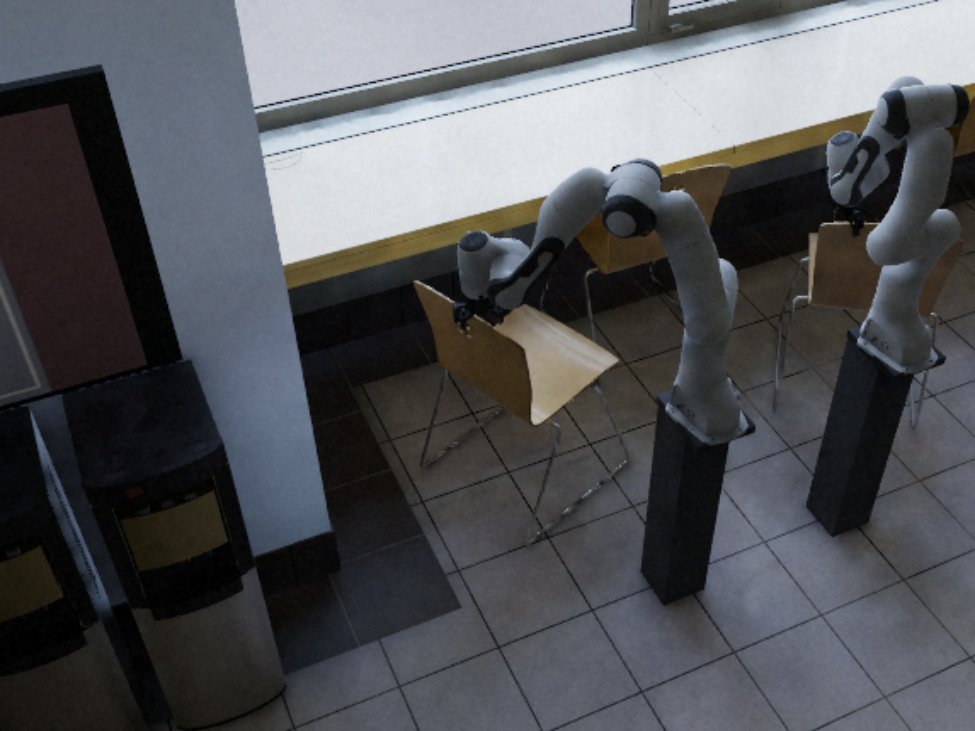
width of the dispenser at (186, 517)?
0.30 metres

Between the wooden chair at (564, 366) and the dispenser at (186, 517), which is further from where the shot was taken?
the wooden chair

